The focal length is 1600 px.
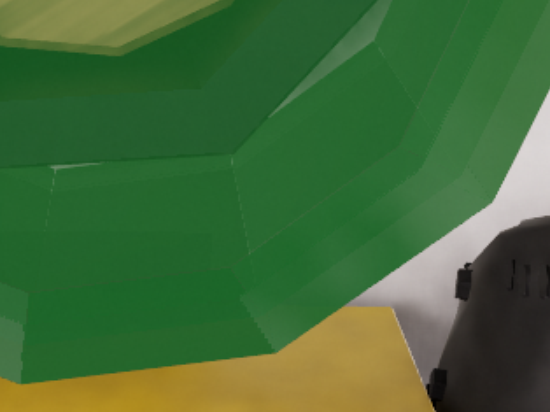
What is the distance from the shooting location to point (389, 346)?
0.12 m

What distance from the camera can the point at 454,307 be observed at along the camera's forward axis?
13.6 centimetres

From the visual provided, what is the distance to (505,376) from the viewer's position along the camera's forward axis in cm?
11.0

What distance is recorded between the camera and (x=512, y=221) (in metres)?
0.13

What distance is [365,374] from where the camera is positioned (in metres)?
0.12

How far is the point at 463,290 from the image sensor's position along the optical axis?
117 millimetres

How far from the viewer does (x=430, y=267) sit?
13.4 cm

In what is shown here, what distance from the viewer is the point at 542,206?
0.13 meters
